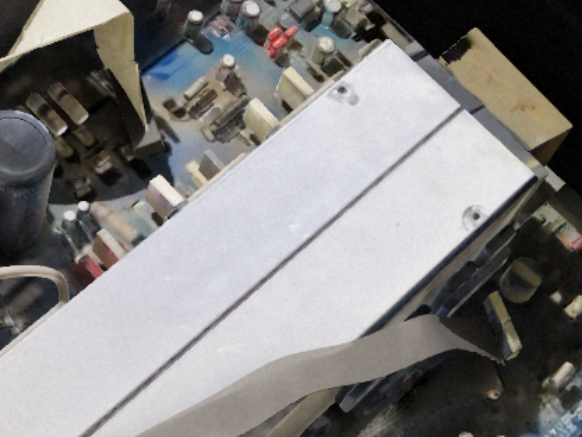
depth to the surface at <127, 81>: 27.9in
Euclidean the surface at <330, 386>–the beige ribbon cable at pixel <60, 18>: 6.7in
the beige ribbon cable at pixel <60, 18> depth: 26.8in
